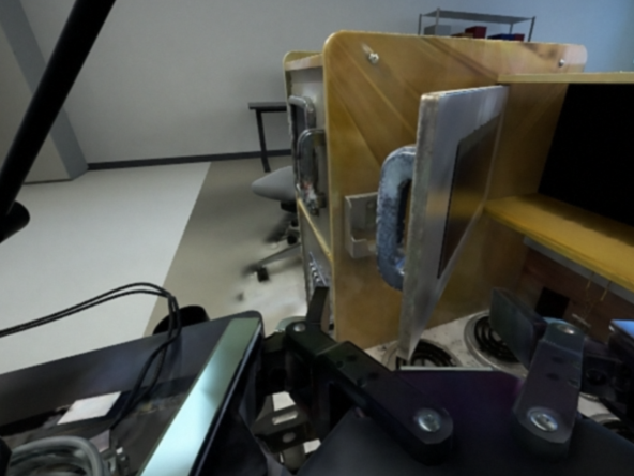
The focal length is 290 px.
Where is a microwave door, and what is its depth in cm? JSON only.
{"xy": [446, 222], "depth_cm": 20.4}
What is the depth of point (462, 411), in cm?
7.3
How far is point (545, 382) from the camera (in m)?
0.07
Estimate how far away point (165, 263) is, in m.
1.71
